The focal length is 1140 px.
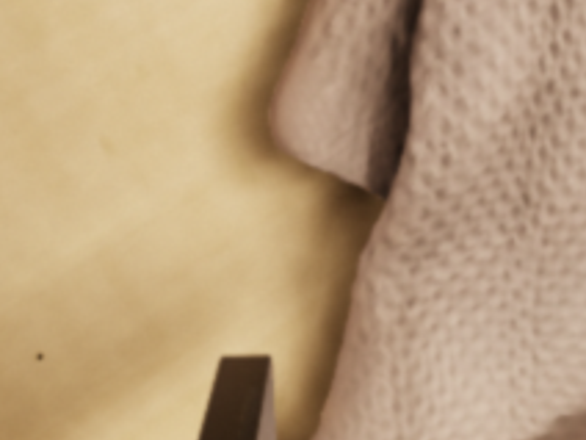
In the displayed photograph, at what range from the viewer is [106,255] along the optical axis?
256 mm

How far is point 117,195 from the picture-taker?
0.253 metres

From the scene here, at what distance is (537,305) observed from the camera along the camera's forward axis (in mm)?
279

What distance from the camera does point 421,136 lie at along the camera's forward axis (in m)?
0.247

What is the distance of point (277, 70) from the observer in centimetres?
26.2

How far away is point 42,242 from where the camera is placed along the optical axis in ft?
0.814

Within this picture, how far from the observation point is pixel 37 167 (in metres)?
0.242

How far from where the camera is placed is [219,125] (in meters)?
0.259

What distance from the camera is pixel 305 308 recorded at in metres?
0.288
